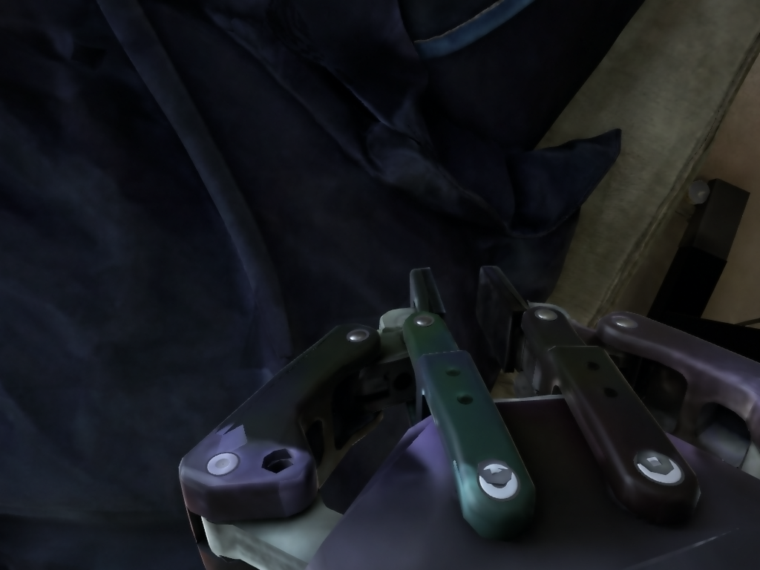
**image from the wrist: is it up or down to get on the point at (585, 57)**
up

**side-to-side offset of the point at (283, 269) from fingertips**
left by 8.1 cm

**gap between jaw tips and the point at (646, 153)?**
43.4 cm

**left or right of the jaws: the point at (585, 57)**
right

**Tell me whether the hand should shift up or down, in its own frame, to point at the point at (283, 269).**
down

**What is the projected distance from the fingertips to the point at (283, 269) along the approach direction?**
12.1 cm

